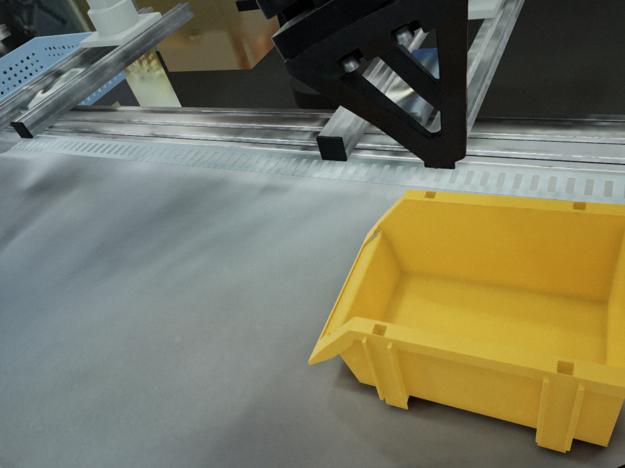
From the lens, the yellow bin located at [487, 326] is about three hundred thirty-two millimetres away.
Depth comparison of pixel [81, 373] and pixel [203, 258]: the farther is pixel [203, 258].
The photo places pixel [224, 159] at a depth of five hundred eighty-seven millimetres.
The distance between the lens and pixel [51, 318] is four hundred fifty-eight millimetres.
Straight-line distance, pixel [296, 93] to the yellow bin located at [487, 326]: one thousand sixty-seven millimetres.
